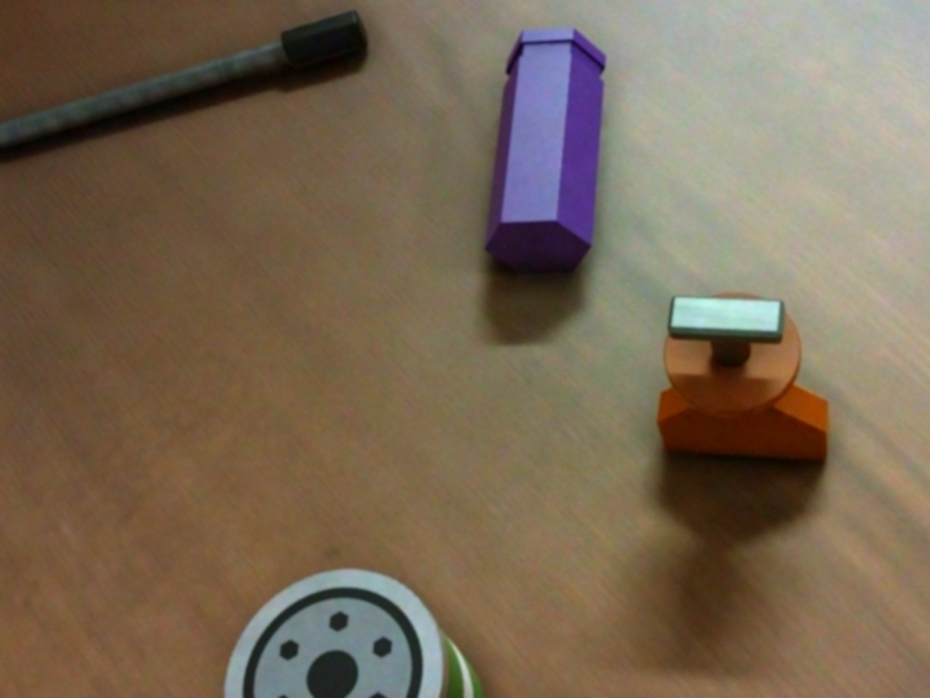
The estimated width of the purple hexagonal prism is 28 mm.
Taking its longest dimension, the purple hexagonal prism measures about 69 mm.
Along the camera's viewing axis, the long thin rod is 421 mm out.
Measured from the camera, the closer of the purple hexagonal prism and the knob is the knob.
